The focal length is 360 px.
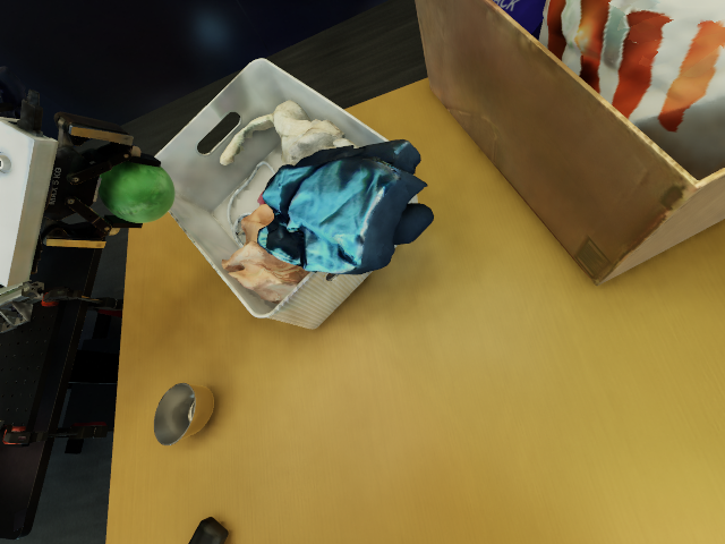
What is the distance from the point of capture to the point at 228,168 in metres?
0.708

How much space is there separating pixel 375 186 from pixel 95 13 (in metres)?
2.063

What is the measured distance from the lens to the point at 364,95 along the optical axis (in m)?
1.699

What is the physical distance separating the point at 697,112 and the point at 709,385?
1.092ft

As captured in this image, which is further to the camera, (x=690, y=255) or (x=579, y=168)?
(x=690, y=255)

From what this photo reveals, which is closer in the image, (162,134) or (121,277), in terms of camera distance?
(121,277)

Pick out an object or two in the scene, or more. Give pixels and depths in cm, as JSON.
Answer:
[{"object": "light beige cloth", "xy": [301, 145], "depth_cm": 56.6}, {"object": "white string", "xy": [233, 231], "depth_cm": 68.5}, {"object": "blue cloth", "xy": [337, 218], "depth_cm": 40.0}, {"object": "metal container", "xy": [192, 402], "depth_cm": 62.2}, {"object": "brown cardboard box", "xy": [493, 76], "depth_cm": 44.1}]

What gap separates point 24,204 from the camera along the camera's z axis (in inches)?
11.02

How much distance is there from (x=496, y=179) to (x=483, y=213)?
6.5cm

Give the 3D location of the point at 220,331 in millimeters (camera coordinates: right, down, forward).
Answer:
(-261, 109, 654)

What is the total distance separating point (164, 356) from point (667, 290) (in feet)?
2.675

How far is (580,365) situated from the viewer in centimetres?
47.6

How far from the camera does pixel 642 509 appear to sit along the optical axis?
1.360 feet

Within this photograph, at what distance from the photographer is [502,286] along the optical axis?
1.760 feet

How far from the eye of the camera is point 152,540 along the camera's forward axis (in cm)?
57.0

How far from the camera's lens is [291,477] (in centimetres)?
53.8

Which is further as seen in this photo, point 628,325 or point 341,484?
point 341,484

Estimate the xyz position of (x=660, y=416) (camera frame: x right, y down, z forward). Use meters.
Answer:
(0.365, 0.177, 0.436)
